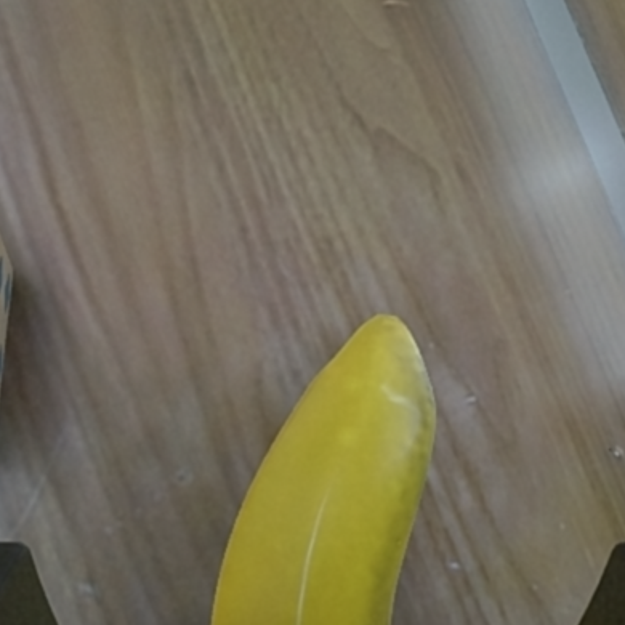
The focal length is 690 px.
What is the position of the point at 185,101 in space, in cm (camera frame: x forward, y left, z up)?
(21.6, 4.0, 6.6)

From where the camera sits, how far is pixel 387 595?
0.473 ft

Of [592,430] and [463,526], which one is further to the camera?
[592,430]

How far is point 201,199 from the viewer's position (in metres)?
0.211

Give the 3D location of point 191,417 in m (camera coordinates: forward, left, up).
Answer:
(0.198, 0.035, -0.030)

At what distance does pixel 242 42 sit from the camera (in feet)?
0.742

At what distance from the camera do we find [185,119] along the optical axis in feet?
0.704

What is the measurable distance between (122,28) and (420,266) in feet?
0.398

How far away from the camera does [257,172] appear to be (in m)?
0.219

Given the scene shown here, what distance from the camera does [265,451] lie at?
0.203 m

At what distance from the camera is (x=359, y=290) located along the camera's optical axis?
0.730 feet

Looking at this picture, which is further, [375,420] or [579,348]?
[579,348]

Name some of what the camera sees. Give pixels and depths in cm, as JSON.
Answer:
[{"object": "toy banana", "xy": [292, 518], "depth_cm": 14.3}]

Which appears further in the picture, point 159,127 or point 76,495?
point 159,127

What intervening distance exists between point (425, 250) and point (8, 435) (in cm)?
14.1

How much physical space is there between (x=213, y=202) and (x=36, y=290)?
59 mm

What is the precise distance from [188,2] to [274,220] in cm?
7.6

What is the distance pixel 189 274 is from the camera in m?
0.206
